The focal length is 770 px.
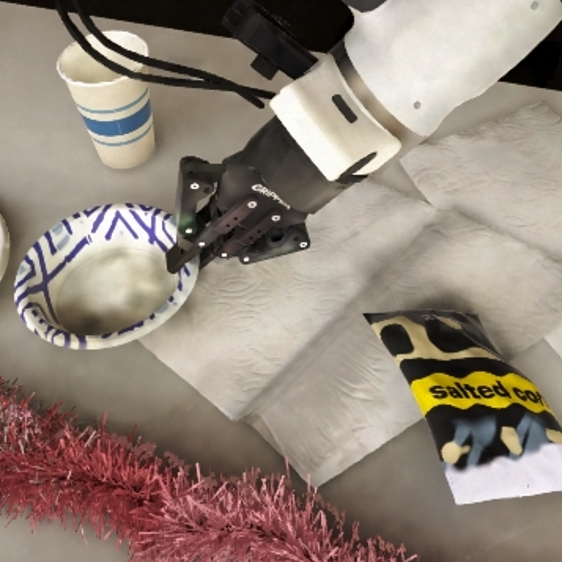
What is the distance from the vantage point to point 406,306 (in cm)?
64.3

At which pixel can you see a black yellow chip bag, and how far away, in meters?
(465, 373), 0.545 meters

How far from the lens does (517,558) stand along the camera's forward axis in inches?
20.41

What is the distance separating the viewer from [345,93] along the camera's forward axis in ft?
1.591

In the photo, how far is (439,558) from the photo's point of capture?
1.710ft

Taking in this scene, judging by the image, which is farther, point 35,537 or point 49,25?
point 49,25

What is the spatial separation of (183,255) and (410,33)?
9.78 inches

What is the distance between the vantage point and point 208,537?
0.493 meters

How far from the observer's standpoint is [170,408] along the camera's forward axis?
0.606m

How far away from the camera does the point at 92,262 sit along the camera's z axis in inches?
26.21

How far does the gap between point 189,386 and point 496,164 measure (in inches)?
14.76

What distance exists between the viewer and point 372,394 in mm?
597

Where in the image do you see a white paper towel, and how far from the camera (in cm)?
(526, 180), 74.2 cm

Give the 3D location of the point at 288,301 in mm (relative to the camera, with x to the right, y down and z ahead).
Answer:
(7, 18, 665)

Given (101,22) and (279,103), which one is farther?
(101,22)

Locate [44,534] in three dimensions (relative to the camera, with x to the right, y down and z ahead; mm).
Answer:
(-167, 179, 546)

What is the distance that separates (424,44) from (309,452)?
0.965 feet

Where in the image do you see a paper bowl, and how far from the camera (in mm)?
(96,299), 639 mm

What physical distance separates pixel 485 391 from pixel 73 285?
0.346 m

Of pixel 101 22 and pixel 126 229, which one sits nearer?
pixel 126 229
